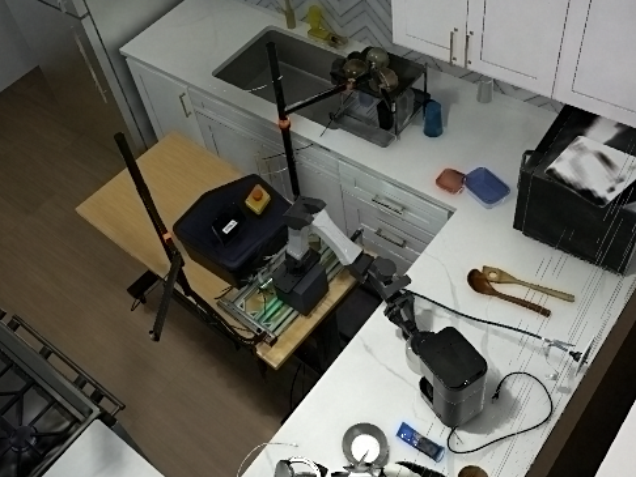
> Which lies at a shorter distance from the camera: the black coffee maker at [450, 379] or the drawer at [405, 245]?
The black coffee maker.
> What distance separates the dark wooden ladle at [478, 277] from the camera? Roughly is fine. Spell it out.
Two hundred thirty-seven centimetres.
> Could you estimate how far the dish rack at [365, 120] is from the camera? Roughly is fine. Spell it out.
Two hundred ninety centimetres.
